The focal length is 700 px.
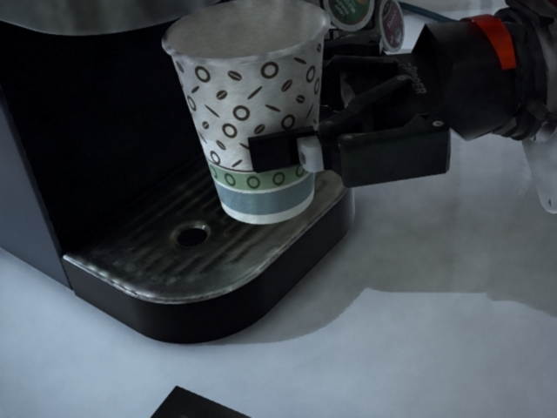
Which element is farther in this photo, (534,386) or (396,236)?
(396,236)

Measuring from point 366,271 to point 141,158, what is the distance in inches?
6.86

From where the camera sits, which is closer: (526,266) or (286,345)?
(286,345)

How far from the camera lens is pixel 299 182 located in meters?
0.414

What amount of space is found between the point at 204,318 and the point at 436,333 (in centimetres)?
14.0

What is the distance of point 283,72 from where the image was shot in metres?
0.361

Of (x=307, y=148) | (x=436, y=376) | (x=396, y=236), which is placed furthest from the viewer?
(x=396, y=236)

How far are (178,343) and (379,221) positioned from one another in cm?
17.4

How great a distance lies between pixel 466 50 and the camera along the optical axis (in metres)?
0.391

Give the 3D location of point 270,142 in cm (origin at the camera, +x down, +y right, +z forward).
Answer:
(-3.6, -0.4, 37.7)

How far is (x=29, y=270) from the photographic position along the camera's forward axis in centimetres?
50.9

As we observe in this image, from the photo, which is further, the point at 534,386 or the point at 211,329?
the point at 211,329

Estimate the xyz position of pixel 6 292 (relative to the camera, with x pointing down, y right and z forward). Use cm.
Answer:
(5.8, -19.1, 49.3)

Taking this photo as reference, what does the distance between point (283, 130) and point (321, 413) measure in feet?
0.515

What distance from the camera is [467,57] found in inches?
15.30

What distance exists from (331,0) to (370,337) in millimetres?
270

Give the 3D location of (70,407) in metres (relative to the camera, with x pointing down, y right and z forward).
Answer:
(0.115, -0.120, 0.406)

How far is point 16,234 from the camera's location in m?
0.490

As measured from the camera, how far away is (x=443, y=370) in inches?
15.75

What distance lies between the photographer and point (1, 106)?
1.301 ft

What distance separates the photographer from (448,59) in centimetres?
40.9

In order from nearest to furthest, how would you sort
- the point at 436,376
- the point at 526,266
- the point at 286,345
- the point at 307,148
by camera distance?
the point at 307,148, the point at 436,376, the point at 286,345, the point at 526,266

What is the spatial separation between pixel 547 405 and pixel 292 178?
18.6 centimetres
